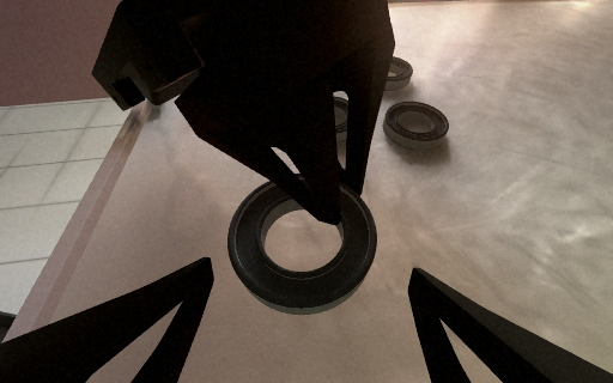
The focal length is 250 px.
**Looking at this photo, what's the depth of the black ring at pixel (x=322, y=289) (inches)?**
4.3 inches

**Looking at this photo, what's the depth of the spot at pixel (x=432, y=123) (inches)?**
11.7 inches

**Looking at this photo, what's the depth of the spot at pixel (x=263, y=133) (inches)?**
3.0 inches

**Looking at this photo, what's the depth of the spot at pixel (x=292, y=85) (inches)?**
2.4 inches

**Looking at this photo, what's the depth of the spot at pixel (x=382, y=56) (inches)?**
3.6 inches

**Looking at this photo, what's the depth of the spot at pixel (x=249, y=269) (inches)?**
4.5 inches

